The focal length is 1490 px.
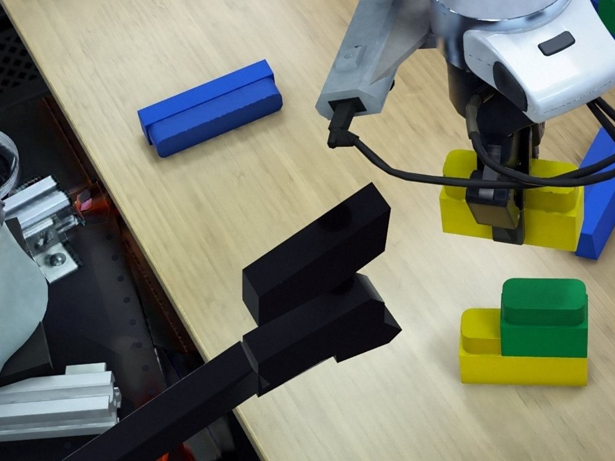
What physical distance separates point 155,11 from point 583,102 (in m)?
0.71

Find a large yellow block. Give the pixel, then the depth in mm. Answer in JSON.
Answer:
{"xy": [516, 370], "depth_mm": 1130}

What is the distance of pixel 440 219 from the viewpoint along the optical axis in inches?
49.63

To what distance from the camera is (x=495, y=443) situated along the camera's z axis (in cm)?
111.4

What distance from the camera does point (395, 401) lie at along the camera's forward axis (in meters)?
1.15

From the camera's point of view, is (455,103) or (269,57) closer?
(455,103)

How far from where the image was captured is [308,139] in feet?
4.40

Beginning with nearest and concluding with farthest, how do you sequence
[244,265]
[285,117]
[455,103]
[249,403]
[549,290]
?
[455,103] < [549,290] < [249,403] < [244,265] < [285,117]

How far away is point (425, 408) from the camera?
3.746ft

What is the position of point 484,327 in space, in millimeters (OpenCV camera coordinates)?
(132, 72, 1111)

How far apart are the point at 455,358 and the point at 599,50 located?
377mm

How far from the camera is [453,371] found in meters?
1.16

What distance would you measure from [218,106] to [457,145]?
0.22 m

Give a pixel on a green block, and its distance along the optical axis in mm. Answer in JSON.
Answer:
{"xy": [527, 328], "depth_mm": 1087}

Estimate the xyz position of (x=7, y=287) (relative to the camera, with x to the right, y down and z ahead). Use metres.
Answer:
(-0.245, 0.047, 1.218)

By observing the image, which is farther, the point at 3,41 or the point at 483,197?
the point at 3,41

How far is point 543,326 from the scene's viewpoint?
108.4cm

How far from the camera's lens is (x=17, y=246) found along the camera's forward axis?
1.25 metres

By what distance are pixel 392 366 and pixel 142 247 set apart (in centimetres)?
25.8
